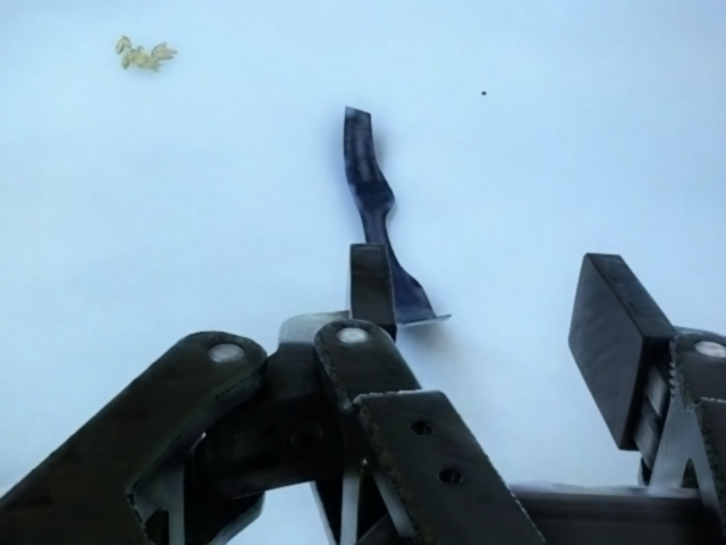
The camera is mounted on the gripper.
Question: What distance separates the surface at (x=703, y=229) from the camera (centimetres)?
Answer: 27 centimetres

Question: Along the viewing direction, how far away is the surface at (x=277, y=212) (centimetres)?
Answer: 26 centimetres

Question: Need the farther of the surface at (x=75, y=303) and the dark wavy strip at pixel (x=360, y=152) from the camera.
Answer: The dark wavy strip at pixel (x=360, y=152)

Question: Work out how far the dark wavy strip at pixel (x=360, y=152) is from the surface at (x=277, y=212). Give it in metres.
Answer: 0.03 metres

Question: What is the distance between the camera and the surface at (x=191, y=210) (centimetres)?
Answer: 26 centimetres

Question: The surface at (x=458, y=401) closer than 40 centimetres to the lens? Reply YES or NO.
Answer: YES

